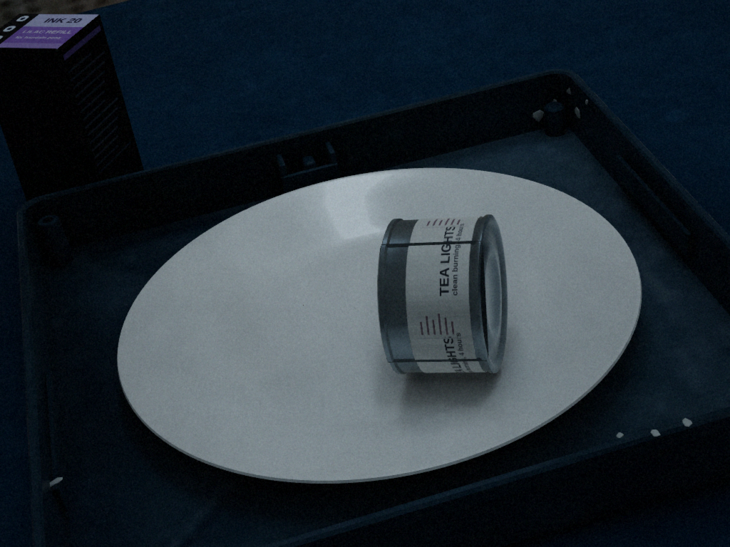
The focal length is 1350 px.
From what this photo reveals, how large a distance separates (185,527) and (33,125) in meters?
0.254

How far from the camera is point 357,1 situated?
86.9cm

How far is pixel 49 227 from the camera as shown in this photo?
630 mm

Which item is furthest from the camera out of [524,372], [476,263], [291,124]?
[291,124]

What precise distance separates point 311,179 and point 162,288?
108mm

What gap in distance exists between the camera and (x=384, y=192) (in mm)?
616

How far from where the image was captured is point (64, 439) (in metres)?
0.528

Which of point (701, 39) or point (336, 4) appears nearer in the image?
point (701, 39)

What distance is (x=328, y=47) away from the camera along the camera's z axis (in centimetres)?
81.6

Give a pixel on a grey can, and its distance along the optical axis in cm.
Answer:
(443,229), 48.7 cm

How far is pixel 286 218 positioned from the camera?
612 millimetres

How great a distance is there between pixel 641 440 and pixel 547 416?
0.041m

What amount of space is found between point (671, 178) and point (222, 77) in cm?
33.0

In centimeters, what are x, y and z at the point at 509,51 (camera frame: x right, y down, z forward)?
(8.2, -12.6, 77.0)

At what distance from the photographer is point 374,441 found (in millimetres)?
481

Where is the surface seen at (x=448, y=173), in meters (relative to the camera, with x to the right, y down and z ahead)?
(0.038, -0.046, 0.615)

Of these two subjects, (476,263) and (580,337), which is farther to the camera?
(580,337)

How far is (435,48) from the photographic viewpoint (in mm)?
790
